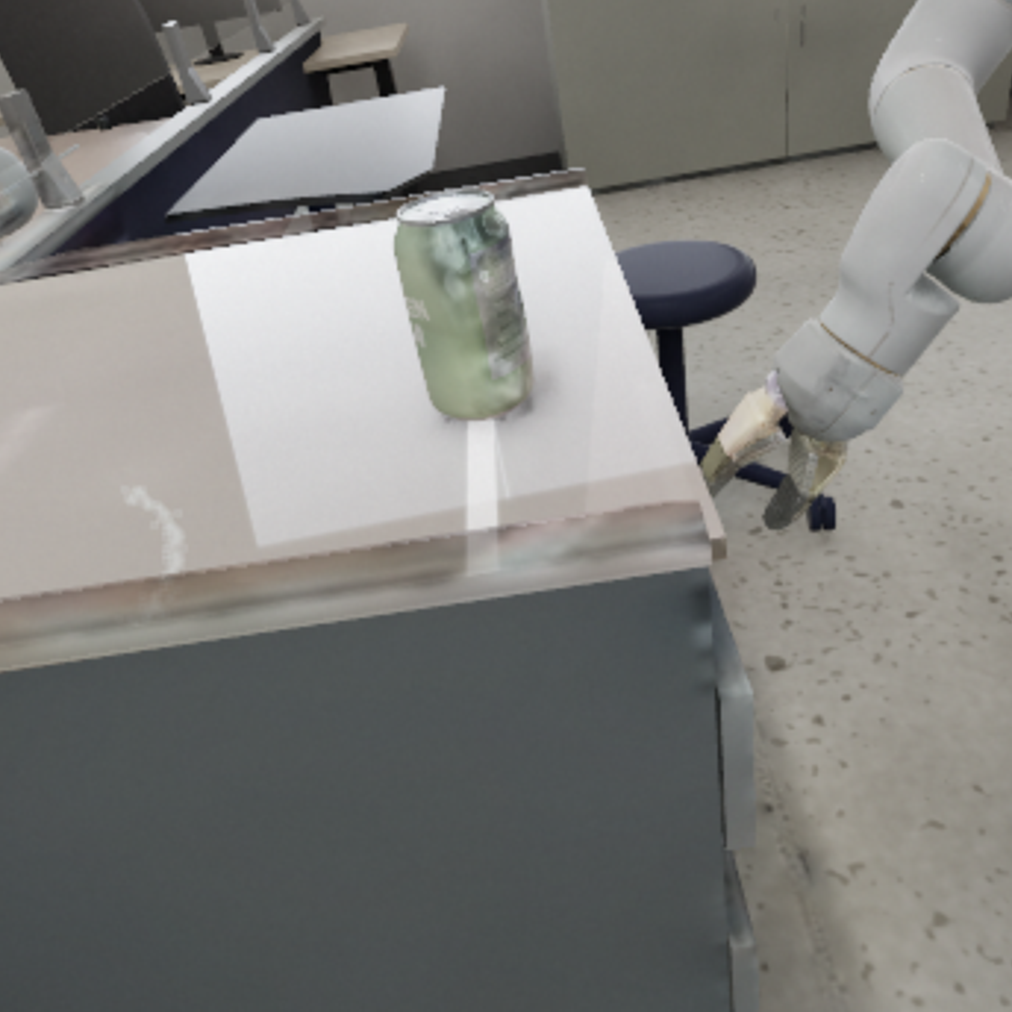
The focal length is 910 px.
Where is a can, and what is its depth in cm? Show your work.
Location: (480, 328)
Edge pixels: (442, 191), (485, 420)
Span in the image = sqrt((485 - 442)**2 + (420 - 191)**2) = 233 px
Physical span ~ 13.2 cm
Distance = focal length * physical span / span in the image = 910 * 13.2 / 233 = 51.6 cm
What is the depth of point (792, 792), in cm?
130.5
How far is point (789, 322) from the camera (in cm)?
257.4
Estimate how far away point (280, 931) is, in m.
0.580
